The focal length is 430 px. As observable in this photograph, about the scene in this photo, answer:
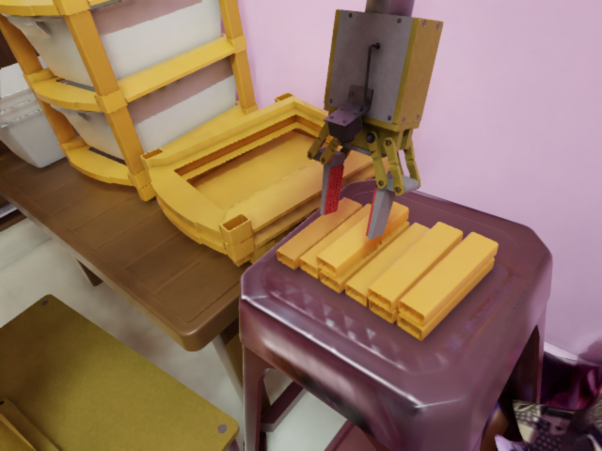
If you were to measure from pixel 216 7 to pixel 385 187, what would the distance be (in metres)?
0.607

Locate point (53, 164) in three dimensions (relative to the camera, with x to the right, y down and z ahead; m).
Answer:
(-0.555, -0.136, 0.966)

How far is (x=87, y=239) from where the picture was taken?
2.412 feet

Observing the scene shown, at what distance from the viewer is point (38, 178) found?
0.925 m

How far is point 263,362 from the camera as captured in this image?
54.0cm

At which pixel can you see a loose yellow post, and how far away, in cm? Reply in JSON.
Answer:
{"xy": [470, 259], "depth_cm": 46.3}

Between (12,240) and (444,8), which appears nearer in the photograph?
(444,8)

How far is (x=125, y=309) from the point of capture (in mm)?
1180

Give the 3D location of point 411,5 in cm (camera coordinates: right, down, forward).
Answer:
(9.6, -19.1, 37.3)

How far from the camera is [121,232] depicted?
73.9 centimetres

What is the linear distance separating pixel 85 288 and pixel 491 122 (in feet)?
3.782

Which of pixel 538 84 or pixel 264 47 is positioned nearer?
pixel 538 84

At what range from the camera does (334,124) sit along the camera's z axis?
0.394 meters

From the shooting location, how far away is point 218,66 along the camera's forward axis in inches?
34.14

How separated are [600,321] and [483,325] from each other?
447mm

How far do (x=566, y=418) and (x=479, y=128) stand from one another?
436 millimetres

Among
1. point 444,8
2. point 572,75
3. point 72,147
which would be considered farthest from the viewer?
point 72,147

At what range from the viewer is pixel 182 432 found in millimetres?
592
